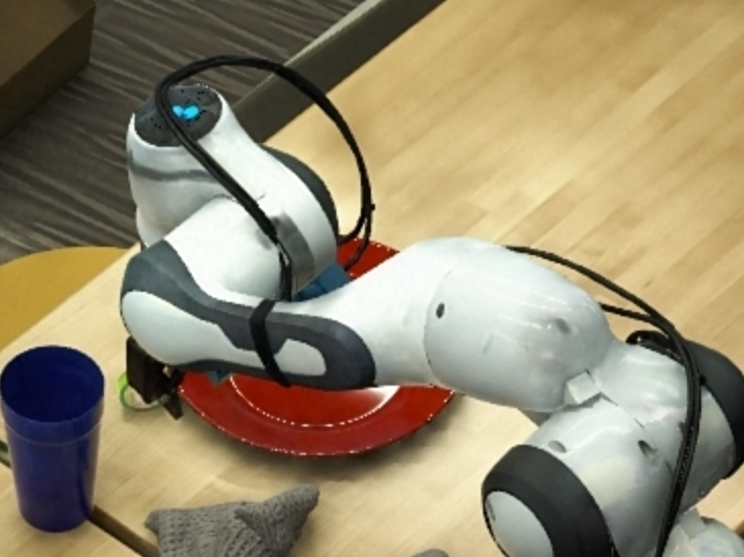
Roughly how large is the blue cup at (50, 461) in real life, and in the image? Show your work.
Physical size ≈ 16.3 cm
Edge pixels: (50, 344), (50, 532)
Apparent size = 532 − 344 = 188 px
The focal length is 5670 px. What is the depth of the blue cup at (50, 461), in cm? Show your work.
Depth = focal length × physical size / apparent size = 5670 × 16.3 / 188 = 491.6 cm
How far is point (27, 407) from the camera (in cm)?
470.3
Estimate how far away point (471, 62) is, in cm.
510.6
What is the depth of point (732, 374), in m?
4.027
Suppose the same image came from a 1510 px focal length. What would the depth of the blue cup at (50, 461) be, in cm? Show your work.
Depth = focal length × physical size / apparent size = 1510 × 16.3 / 188 = 130.9 cm
